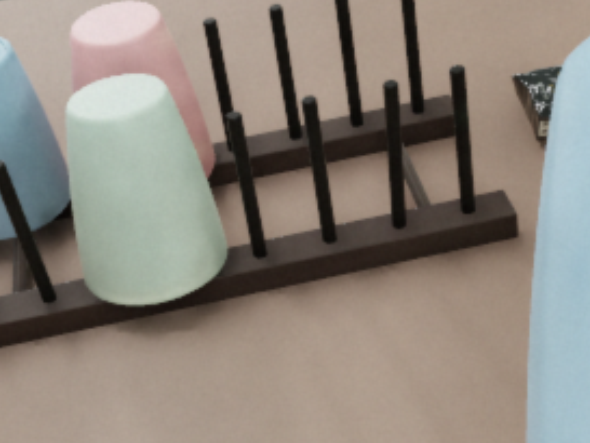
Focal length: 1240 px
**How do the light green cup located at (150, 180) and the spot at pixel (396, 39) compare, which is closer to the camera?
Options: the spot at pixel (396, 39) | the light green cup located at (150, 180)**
the light green cup located at (150, 180)

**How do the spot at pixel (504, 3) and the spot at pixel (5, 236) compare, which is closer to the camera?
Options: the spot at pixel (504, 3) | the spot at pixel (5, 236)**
the spot at pixel (5, 236)

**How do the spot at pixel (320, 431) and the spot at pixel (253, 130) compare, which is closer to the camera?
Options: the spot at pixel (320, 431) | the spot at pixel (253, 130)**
the spot at pixel (320, 431)

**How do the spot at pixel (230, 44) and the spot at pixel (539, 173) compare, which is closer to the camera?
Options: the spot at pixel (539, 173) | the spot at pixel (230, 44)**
the spot at pixel (539, 173)

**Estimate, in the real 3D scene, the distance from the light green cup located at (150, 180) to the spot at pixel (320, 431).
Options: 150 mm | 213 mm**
150 mm

